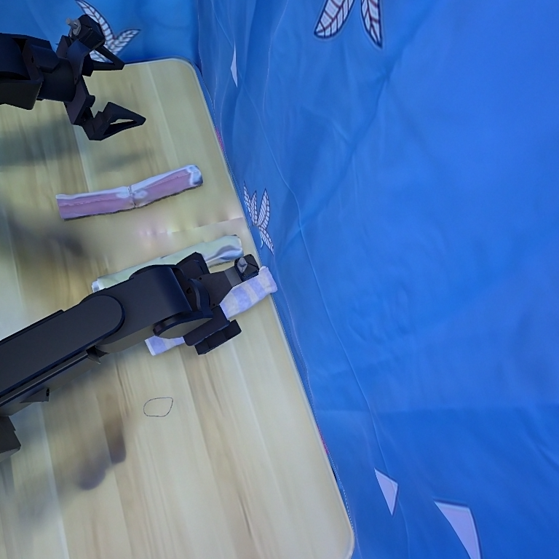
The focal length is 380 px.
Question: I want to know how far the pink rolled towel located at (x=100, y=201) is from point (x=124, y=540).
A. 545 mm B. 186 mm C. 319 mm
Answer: A

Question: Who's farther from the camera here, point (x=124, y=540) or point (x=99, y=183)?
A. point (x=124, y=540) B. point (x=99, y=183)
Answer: B

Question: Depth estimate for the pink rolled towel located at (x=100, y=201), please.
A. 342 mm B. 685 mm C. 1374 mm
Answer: B

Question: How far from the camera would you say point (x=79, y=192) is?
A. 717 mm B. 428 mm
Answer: A

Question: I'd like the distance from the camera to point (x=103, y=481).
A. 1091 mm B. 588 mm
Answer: B

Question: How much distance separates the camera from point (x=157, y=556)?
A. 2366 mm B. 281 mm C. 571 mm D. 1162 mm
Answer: C

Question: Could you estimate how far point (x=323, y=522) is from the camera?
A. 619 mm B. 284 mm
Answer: A

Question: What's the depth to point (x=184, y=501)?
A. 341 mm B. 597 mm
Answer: B

